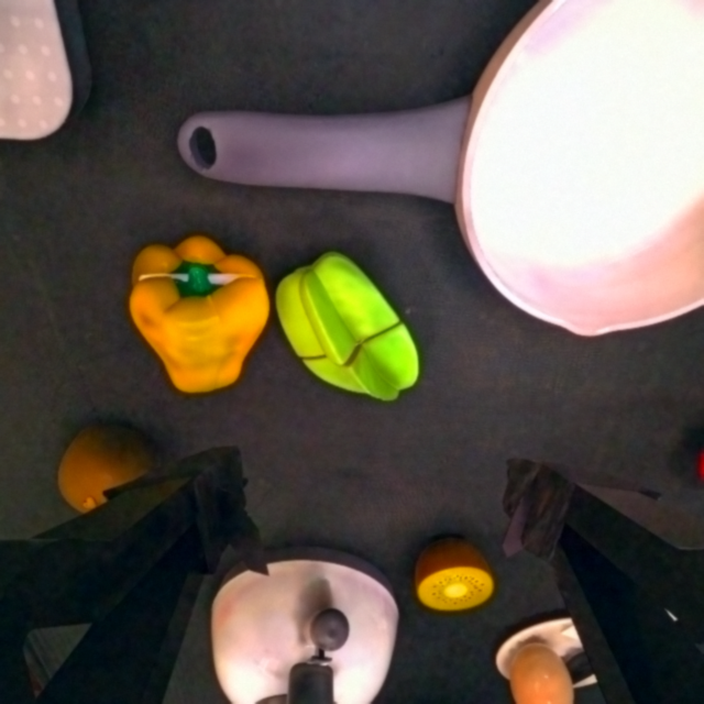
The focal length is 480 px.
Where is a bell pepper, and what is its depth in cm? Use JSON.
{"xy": [178, 329], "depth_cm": 16.2}
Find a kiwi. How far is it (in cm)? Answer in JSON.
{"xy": [464, 569], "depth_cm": 27.2}
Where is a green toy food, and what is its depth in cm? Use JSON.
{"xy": [336, 298], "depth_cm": 18.1}
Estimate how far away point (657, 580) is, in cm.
7.6
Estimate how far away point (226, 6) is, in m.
0.156
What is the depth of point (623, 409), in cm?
24.7
